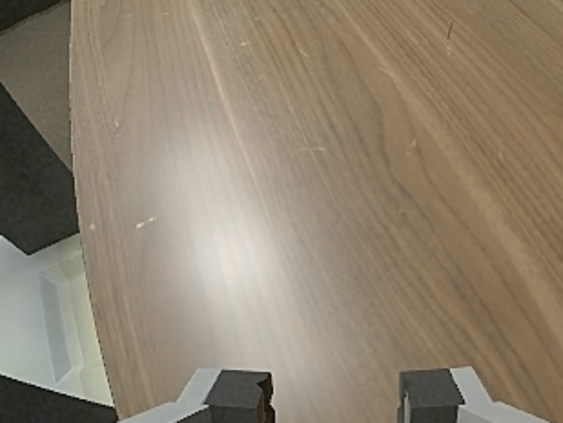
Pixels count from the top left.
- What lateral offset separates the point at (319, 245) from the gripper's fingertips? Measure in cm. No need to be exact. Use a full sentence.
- The sideways correction needed to align the end effector with the point at (319, 245) is 1 cm left.
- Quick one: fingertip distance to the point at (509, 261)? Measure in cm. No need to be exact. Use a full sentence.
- The separation between the fingertips and the point at (509, 261) measures 16 cm.
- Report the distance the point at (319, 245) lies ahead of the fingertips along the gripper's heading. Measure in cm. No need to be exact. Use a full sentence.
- Ignoring sideways offset, the point at (319, 245) is ahead of the fingertips along the approach axis by 15 cm.
